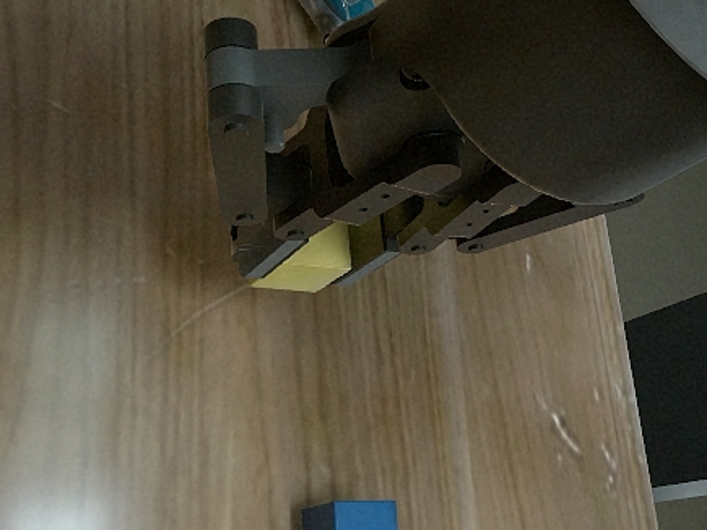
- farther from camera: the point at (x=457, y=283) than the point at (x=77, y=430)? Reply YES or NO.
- YES.
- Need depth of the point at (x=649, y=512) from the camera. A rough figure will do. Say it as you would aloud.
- Thirty-nine centimetres.
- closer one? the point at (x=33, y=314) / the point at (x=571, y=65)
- The point at (x=571, y=65).
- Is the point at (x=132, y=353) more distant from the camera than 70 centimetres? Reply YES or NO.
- NO.
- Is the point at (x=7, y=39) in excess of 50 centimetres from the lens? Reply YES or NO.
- NO.
